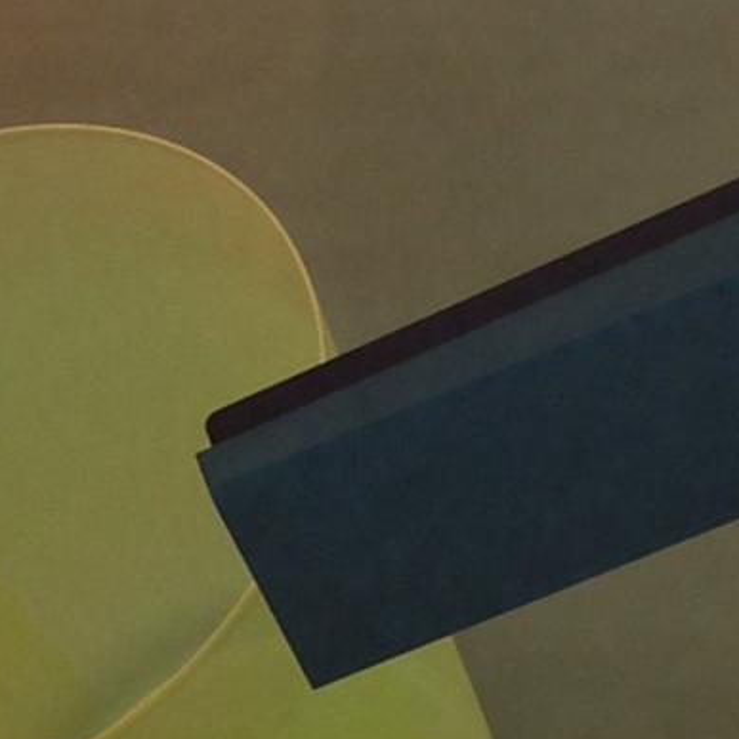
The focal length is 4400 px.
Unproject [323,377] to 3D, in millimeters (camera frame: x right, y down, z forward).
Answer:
(-3, 0, 257)

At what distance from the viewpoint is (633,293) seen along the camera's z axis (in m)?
0.254

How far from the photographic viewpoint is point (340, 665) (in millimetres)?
267

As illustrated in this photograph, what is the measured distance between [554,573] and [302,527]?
1.8cm

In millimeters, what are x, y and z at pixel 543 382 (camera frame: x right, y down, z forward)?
(10, 1, 254)

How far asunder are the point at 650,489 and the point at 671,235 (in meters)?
0.016

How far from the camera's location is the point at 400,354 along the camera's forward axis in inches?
10.11

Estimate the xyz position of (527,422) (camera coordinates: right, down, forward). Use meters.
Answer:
(0.009, 0.003, 0.256)

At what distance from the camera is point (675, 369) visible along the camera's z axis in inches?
10.09

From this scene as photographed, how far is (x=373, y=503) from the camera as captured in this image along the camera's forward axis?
0.846 feet

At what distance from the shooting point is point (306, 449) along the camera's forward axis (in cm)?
25.4

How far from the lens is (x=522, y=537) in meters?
0.263

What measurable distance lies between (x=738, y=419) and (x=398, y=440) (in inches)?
0.83

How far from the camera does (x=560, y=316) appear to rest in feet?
0.834

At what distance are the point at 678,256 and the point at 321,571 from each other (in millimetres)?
29

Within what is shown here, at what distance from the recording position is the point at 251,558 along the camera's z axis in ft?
0.848
